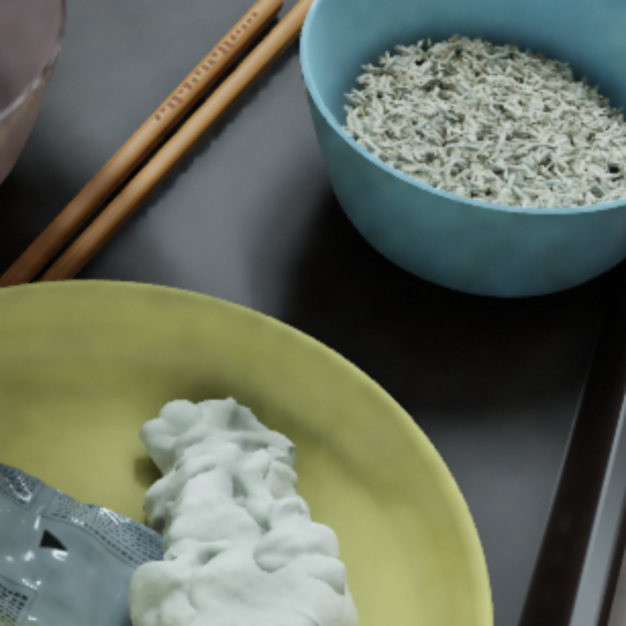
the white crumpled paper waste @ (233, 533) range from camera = 37 cm
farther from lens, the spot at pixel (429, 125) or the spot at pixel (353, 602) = the spot at pixel (429, 125)
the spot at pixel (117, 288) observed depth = 42 cm
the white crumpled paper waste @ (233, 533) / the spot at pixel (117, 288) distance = 8 cm
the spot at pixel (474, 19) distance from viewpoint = 51 cm
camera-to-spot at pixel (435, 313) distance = 46 cm
